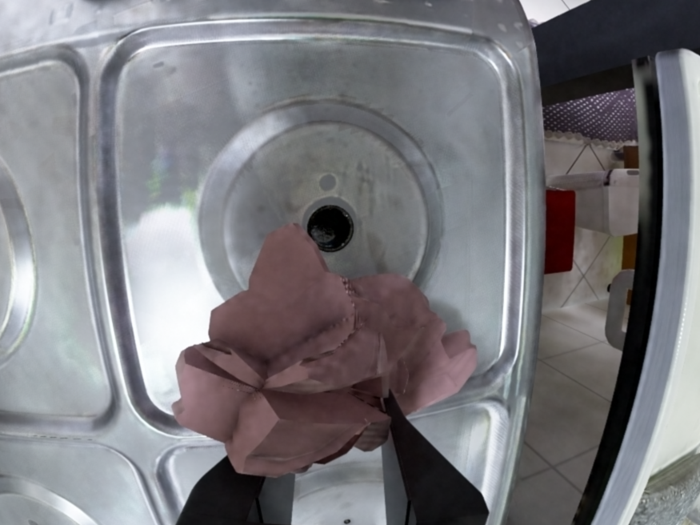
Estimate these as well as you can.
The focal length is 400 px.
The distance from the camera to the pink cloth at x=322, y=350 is 10.5 centimetres.
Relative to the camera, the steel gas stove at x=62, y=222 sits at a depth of 17.4 centimetres.
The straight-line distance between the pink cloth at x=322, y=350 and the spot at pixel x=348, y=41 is 16.8 centimetres.
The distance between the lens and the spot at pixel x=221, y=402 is 9.6 centimetres.
